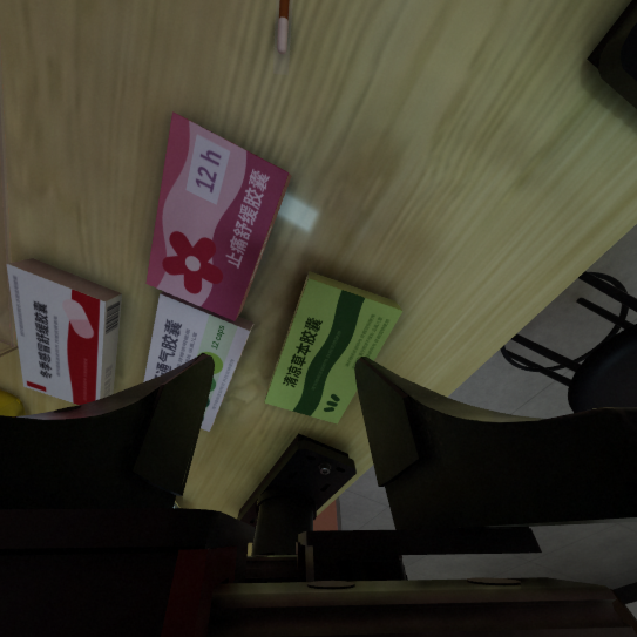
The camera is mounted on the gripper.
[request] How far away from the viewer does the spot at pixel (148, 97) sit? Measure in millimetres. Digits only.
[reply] 152
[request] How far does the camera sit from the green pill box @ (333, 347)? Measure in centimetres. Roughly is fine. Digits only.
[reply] 20
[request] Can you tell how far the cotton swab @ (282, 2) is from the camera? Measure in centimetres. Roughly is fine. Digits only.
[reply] 14
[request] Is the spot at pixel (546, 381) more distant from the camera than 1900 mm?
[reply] No
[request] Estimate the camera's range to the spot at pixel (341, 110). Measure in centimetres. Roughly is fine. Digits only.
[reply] 16
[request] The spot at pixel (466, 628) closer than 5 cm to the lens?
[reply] Yes
